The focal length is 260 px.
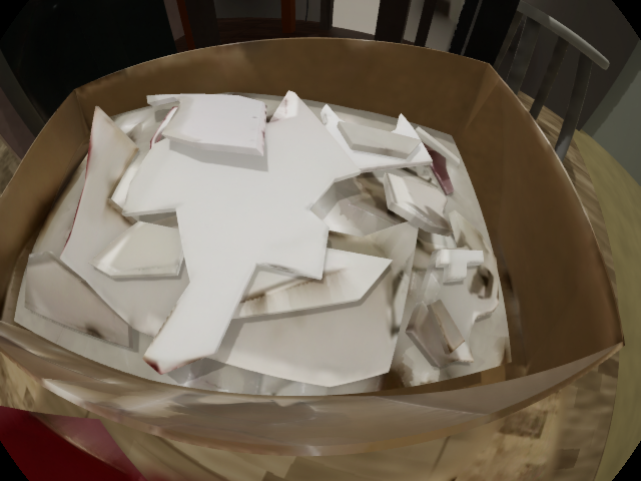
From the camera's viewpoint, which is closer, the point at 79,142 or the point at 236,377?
the point at 236,377

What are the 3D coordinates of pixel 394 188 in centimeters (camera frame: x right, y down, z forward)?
(6.9, -4.8, 23.4)

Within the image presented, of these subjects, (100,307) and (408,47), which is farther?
(408,47)

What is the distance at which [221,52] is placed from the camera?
218mm

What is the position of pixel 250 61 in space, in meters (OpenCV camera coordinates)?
(-0.077, -0.198, 0.234)

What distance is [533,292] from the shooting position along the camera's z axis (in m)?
0.26

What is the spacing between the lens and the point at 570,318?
0.521 feet

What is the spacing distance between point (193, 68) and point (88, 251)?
225mm

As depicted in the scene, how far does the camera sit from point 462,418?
76 millimetres

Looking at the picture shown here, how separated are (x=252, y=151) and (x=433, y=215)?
0.17 metres

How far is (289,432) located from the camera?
0.08 meters

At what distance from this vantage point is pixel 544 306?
0.23 metres

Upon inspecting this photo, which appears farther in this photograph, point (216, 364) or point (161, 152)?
point (161, 152)

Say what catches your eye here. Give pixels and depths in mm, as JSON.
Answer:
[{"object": "foam scrap", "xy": [458, 271], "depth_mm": 204}]

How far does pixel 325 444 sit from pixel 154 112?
0.36 m

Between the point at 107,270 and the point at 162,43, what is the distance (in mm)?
541

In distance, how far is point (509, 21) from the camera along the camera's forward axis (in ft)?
0.69

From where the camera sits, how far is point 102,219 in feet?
0.58
